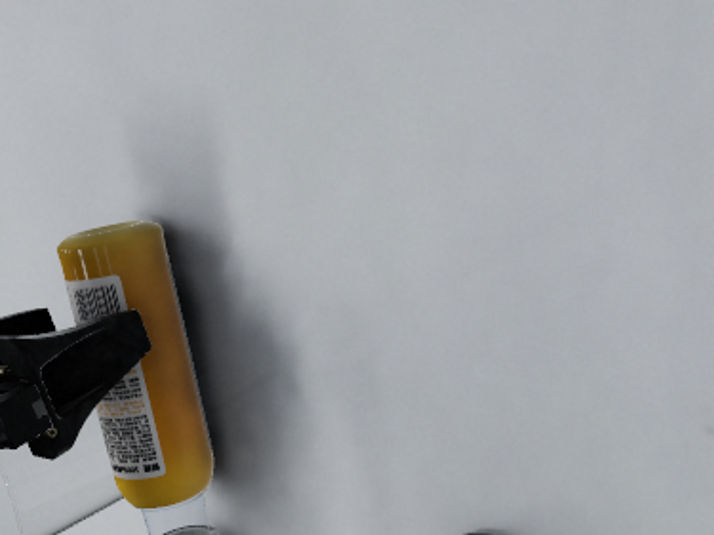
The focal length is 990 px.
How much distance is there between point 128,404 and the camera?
488 millimetres

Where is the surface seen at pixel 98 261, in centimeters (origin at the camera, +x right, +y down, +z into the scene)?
(-12.5, -0.3, 47.6)

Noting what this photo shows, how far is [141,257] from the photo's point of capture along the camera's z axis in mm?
483

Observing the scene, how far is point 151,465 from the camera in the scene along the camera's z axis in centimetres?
49.3

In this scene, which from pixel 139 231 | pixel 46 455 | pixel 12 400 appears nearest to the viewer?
pixel 12 400

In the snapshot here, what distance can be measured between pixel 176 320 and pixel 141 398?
0.043 metres

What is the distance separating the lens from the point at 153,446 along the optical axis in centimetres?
49.2

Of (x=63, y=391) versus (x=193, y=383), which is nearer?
(x=63, y=391)

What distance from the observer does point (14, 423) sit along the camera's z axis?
38.6cm

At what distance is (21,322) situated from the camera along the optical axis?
0.511 m

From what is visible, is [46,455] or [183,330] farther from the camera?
[183,330]

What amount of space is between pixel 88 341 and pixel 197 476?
0.106m

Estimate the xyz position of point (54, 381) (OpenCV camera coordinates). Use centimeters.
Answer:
(-13.2, 5.0, 42.7)

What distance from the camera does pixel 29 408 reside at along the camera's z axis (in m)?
0.391

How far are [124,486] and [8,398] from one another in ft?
0.434

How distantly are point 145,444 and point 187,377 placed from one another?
0.039m

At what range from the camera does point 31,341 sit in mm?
403

